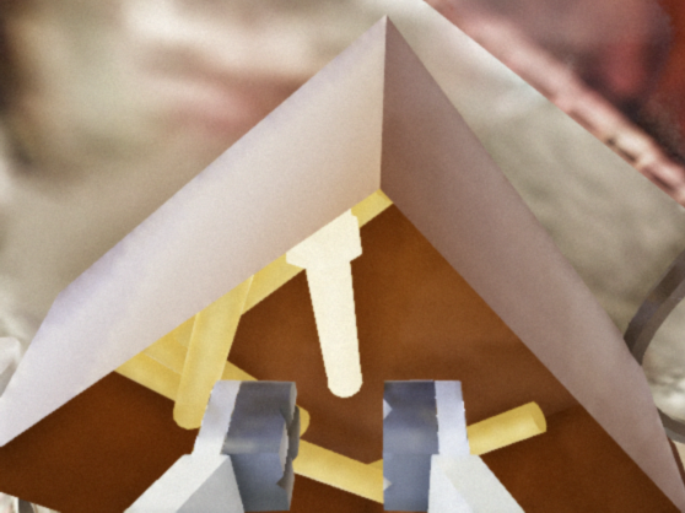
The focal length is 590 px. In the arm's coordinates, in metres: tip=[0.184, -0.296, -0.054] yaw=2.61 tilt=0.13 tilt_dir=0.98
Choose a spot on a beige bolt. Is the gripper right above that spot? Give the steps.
Beige bolt: at (335, 354)
Where the gripper would land: (344, 359)
Offset right in the image ≈ -0.002 m
Offset up in the image ≈ 0.003 m
Image right, in the arm's axes = (cos(yaw), sin(yaw)) = (cos(2.61), sin(2.61)) = (-0.862, 0.507)
Image up, in the arm's axes = (-sin(yaw), cos(yaw)) = (-0.507, -0.862)
Move = offset right · image right + offset up · image up = -0.002 · (-0.862, 0.507) + 0.003 · (-0.507, -0.862) = (0.000, -0.004) m
New position = tip + move = (0.184, -0.296) + (0.000, -0.004) = (0.184, -0.300) m
Distance to move = √(0.000² + (-0.004)²) = 0.004 m
Lined up (within 0.02 m)? 0.004 < 0.02, so yes
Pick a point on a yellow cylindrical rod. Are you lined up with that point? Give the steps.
Yellow cylindrical rod: at (527, 414)
Where the gripper would land: (344, 359)
Offset right in the image ≈ 0.045 m
Offset up in the image ≈ -0.033 m
Image right, in the arm's axes = (cos(yaw), sin(yaw)) = (cos(2.61), sin(2.61)) = (-0.862, 0.507)
Image up, in the arm's axes = (-sin(yaw), cos(yaw)) = (-0.507, -0.862)
Move = offset right · image right + offset up · image up = 0.045 · (-0.862, 0.507) + (-0.033) · (-0.507, -0.862) = (-0.022, 0.051) m
New position = tip + move = (0.184, -0.296) + (-0.022, 0.051) = (0.162, -0.245) m
Distance to move = √((-0.022)² + 0.051²) = 0.056 m
Lined up (within 0.02 m)? 0.056 ≥ 0.02, so no
